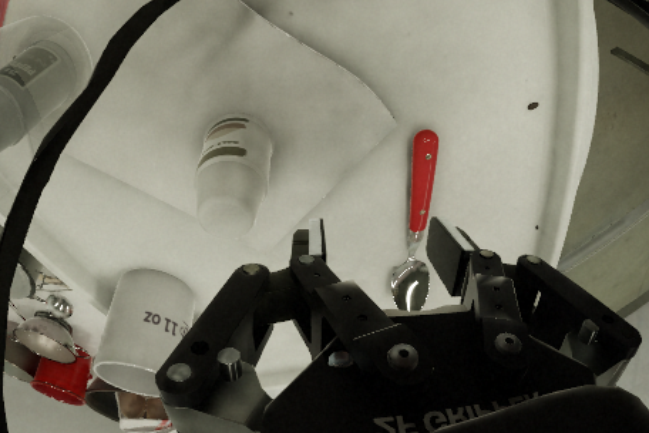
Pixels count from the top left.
Question: how wide would u say the white salt shaker @ (219, 178) is
(Unit: cm) Leave out the unit.
Answer: 3.7

Question: What distance separates the red handled spoon @ (407, 288) from the camera? (Unit: cm) Leave out the unit.
Answer: 32.0

Question: What's the depth of the white salt shaker @ (219, 178) in this frame? (Unit: cm) Leave out the unit.
Answer: 16.0

